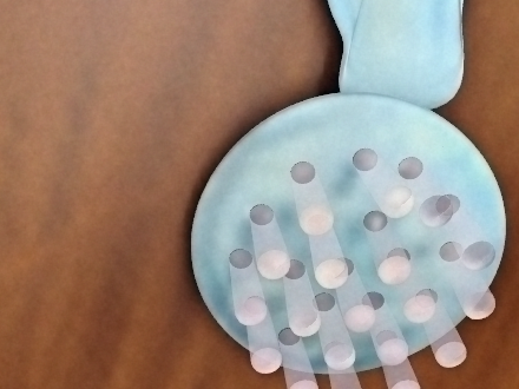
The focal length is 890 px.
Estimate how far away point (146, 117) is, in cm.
12.2
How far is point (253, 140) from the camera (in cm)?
11.2
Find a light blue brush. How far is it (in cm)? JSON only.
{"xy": [393, 192], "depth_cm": 10.3}
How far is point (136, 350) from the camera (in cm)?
13.8
